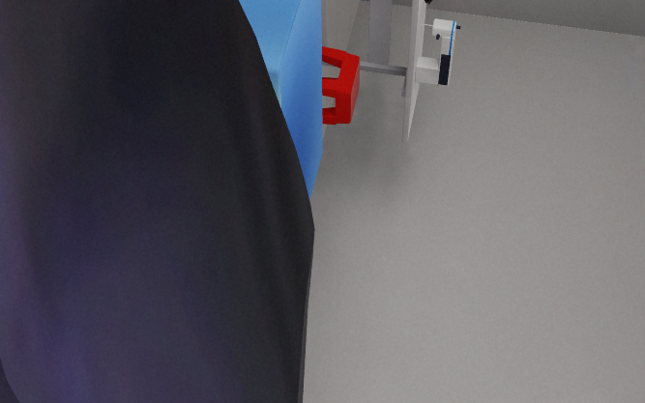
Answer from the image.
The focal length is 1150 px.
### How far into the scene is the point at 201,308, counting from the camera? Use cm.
~21 centimetres

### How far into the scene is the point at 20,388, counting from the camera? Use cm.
~15 centimetres

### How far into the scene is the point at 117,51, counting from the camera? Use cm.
~21 centimetres

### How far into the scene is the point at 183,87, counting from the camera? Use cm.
~23 centimetres

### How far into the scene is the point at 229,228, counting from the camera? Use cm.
~23 centimetres

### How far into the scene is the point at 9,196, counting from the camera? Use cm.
~16 centimetres

